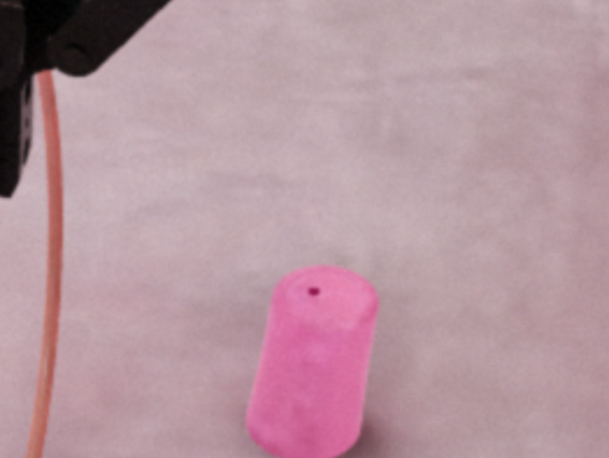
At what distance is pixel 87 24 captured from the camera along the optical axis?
539mm

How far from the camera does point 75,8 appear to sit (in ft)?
1.773

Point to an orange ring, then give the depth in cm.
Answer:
(47, 80), 64.3 cm

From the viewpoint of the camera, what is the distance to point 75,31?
1.772 feet

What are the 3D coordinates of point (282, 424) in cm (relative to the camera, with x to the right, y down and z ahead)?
(-0.6, 5.1, 68.2)

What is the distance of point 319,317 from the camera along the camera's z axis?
66.7 centimetres

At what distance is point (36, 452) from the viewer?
25.90 inches

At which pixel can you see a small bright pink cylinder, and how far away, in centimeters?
[321,361], 66.7 centimeters

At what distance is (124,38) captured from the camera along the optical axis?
54.0cm

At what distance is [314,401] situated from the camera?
26.58 inches

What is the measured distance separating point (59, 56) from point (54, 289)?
13.6cm

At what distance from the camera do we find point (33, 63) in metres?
0.552

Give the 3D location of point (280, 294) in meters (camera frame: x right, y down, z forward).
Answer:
(-0.006, 0.017, 0.672)
